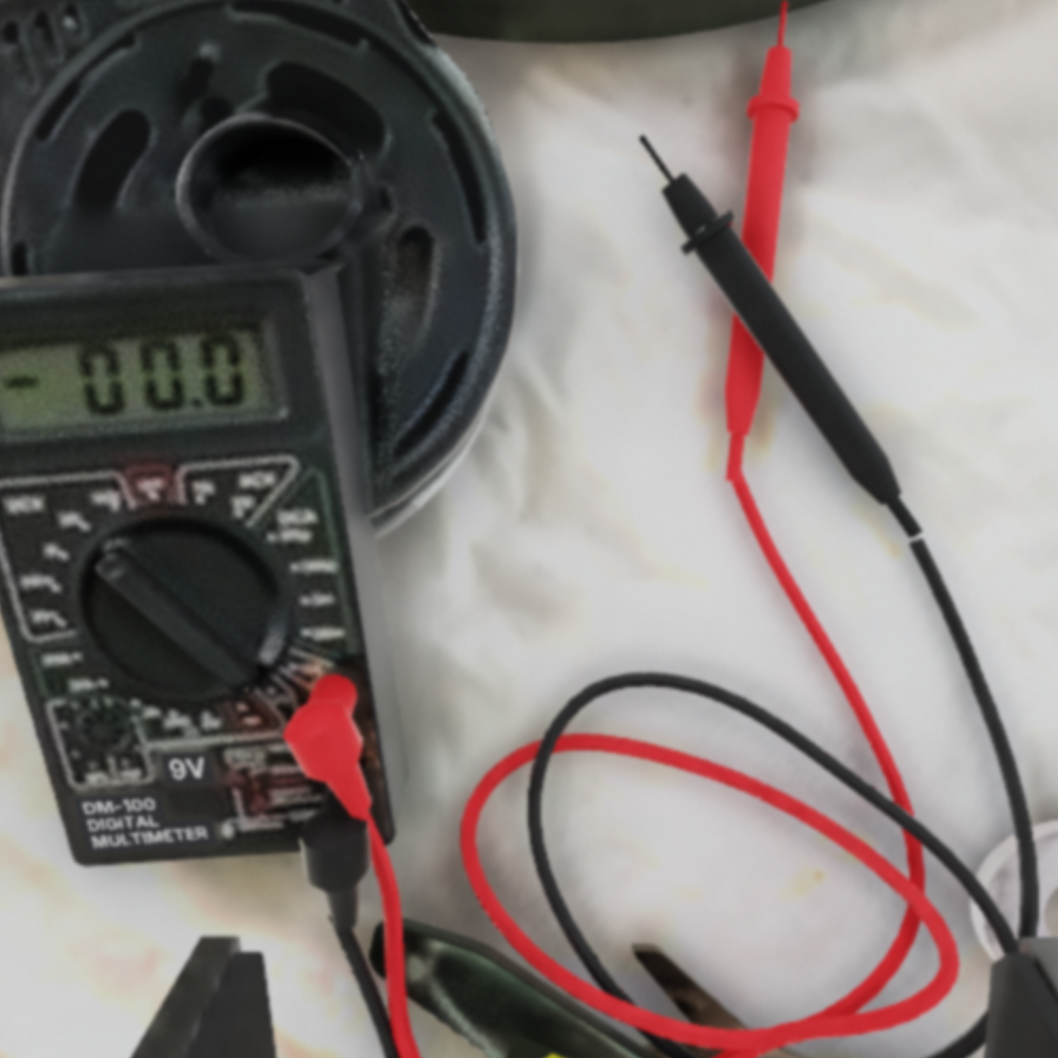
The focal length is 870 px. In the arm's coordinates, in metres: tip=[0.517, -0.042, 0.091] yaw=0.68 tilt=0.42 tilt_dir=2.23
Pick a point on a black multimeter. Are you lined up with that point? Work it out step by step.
Black multimeter: at (155, 592)
Spot straight below the gripper: (597, 784)
Offset right in the image ~ -0.083 m
Offset up in the image ~ 0.047 m
Image right, in the arm's axes = (cos(yaw), sin(yaw)) = (cos(0.68), sin(0.68)) = (0.778, 0.629)
Image up, in the arm's axes = (-sin(yaw), cos(yaw)) = (-0.629, 0.778)
Move = offset right * image right + offset up * image up = -0.083 * (0.778, 0.629) + 0.047 * (-0.629, 0.778) = (-0.094, -0.016) m
Goal = tip + move = (0.517, -0.042) + (-0.094, -0.016) = (0.423, -0.058) m
Length of the move = sqrt((-0.094)**2 + (-0.016)**2) = 0.095 m
Lined up (within 0.02 m)? 0.095 >= 0.02, so no
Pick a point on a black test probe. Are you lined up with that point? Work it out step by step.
Black test probe: at (757, 314)
Spot straight below the gripper: (597, 784)
Offset right in the image ~ 0.037 m
Offset up in the image ~ 0.110 m
Image right, in the arm's axes = (cos(yaw), sin(yaw)) = (cos(0.68), sin(0.68)) = (0.778, 0.629)
Image up, in the arm's axes = (-sin(yaw), cos(yaw)) = (-0.629, 0.778)
Move = offset right * image right + offset up * image up = 0.037 * (0.778, 0.629) + 0.110 * (-0.629, 0.778) = (-0.040, 0.109) m
Goal = tip + move = (0.517, -0.042) + (-0.040, 0.109) = (0.477, 0.067) m
Length of the move = sqrt((-0.040)**2 + 0.109**2) = 0.116 m
Lined up (within 0.02 m)? 0.116 >= 0.02, so no
